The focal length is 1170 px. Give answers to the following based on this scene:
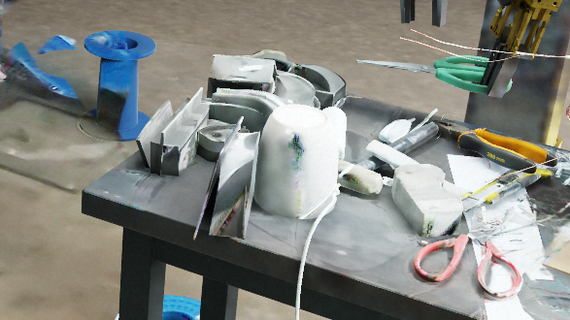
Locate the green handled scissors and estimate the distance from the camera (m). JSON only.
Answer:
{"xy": [452, 74], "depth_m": 1.595}

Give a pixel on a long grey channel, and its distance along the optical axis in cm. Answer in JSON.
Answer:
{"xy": [170, 144], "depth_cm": 141.1}

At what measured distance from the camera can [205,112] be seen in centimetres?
150.9

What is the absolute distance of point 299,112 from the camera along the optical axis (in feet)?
4.495

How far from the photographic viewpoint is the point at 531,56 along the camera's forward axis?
151.6cm

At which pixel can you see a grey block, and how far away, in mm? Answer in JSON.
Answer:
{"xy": [419, 192], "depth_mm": 1383}

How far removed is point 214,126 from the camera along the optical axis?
150.1cm

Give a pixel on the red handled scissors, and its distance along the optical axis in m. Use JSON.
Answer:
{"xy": [484, 228], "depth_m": 1.373}

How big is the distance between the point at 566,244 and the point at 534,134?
569 mm

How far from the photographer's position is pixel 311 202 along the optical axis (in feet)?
4.450

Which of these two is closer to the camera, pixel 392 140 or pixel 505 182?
pixel 505 182

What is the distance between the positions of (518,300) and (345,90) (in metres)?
0.491

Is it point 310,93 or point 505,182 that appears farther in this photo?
point 310,93

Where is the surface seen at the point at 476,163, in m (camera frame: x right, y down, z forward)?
(0.253, 0.004, 1.543)

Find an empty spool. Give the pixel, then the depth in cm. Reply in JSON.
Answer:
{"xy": [119, 58], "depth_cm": 341.5}

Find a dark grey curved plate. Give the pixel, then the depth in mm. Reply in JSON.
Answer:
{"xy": [234, 217], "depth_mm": 1311}

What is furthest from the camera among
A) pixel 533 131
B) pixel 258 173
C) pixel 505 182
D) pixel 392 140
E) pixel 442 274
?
pixel 533 131

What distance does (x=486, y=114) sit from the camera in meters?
1.937

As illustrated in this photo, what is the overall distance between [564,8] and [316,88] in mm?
442

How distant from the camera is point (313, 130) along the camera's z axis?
52.42 inches

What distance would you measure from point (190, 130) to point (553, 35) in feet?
2.249

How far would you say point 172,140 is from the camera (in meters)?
1.422

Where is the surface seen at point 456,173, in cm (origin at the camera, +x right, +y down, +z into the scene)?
(22.3, 1.7, 151.2)
